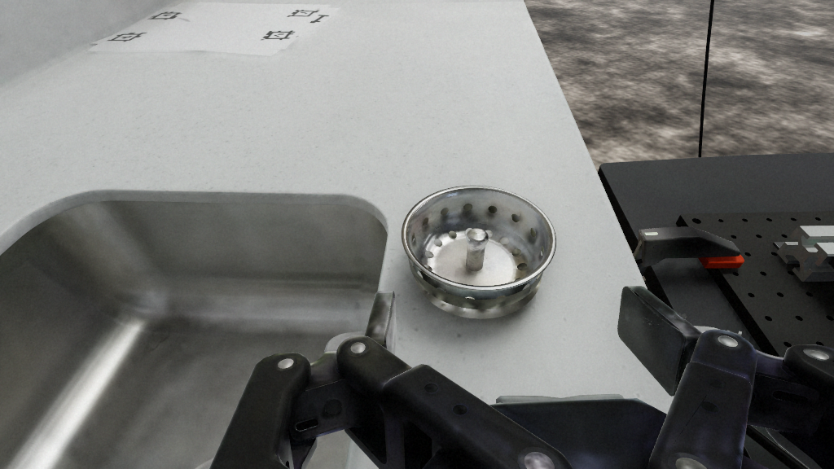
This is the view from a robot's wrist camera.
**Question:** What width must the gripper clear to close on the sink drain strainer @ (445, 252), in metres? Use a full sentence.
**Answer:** The sink drain strainer @ (445, 252) measures 0.075 m across.

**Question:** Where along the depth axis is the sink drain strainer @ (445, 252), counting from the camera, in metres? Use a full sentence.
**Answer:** From the viewpoint of this photo, the sink drain strainer @ (445, 252) is 0.245 m away.

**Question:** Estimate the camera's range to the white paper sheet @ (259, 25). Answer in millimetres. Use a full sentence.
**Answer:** The estimated depth of the white paper sheet @ (259, 25) from the camera is 602 mm.

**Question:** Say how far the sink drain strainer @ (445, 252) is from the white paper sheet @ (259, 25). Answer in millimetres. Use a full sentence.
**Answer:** distance from the sink drain strainer @ (445, 252) to the white paper sheet @ (259, 25) is roughly 540 mm

